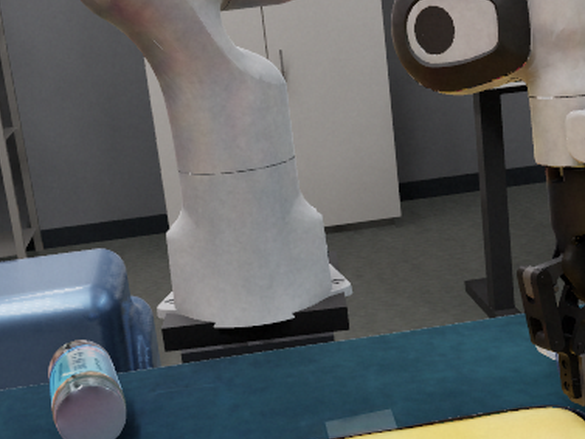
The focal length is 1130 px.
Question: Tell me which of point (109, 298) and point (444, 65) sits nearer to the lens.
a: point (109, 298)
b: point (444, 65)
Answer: b: point (444, 65)

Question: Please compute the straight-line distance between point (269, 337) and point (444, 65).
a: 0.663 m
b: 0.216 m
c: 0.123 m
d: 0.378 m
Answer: d: 0.378 m

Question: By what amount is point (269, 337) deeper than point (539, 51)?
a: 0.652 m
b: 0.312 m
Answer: b: 0.312 m

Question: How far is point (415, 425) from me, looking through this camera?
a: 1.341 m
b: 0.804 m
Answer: b: 0.804 m

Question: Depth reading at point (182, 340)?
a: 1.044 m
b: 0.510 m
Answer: a: 1.044 m

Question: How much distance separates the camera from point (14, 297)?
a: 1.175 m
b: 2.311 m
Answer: a: 1.175 m

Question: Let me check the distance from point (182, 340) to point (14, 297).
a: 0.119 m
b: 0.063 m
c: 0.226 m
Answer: c: 0.226 m

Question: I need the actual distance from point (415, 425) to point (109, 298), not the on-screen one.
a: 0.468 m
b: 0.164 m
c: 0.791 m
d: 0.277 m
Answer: a: 0.468 m

